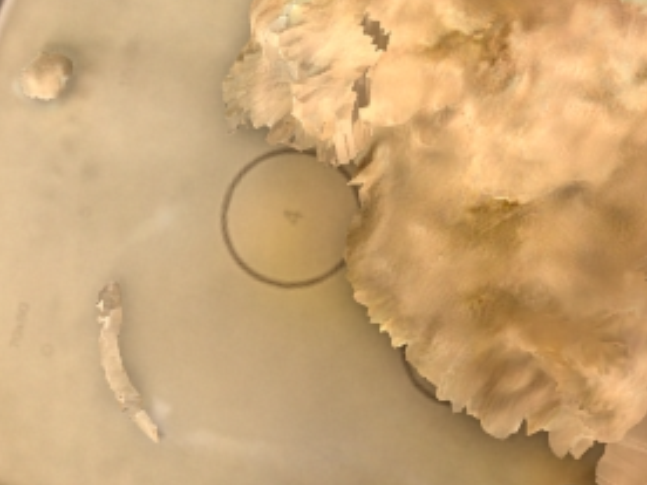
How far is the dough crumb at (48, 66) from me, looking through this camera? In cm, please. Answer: About 25 cm.
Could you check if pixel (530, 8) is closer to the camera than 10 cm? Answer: No.
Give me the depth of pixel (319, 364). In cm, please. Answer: About 23 cm.
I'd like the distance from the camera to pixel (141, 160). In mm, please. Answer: About 248 mm.
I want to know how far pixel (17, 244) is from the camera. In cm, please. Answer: About 25 cm.
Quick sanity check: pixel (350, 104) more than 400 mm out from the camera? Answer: No.
